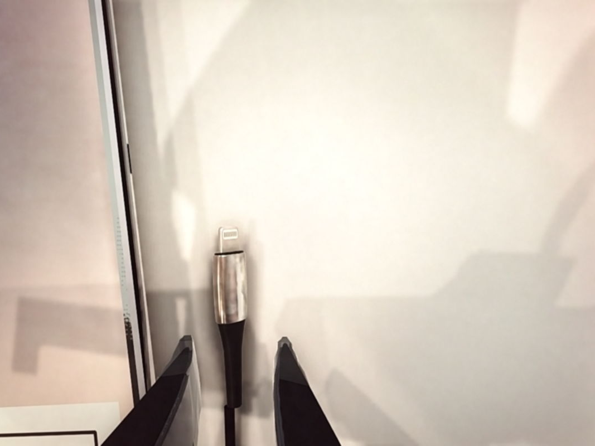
The black charging cable seen at (x=228, y=430) and the spot at (x=184, y=445) differ in depth, and the closer of them is the spot at (x=184, y=445).
The charging plug seen at (x=232, y=316) is at a depth of 120 millimetres.
The 3D distance between the charging plug seen at (x=232, y=316) and the spot at (x=277, y=407) comes to 40 millimetres.
In the real scene, the spot at (x=105, y=241) and the black charging cable seen at (x=228, y=430) are separated by 63 millimetres, point to point.
